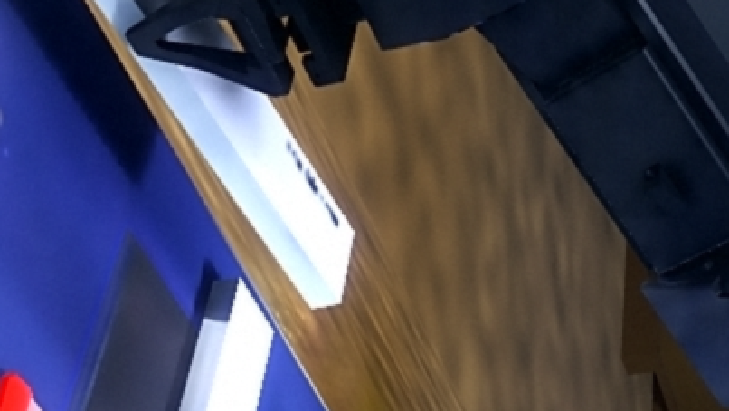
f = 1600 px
Input: Distance of the long white box at x=263, y=158 from camera < 400 mm?
Output: Nope.
Input: Distance of the spot at x=109, y=162 from camera < 400 mm?
Output: Nope.
Input: Distance of the spot at x=471, y=2 from camera < 1000 mm?
Output: Yep.
Input: Distance of the spot at x=245, y=357 from camera < 500 mm?
Output: Nope.
Input: Distance of the spot at x=615, y=201 from camera < 1400 mm?
Output: Yep.
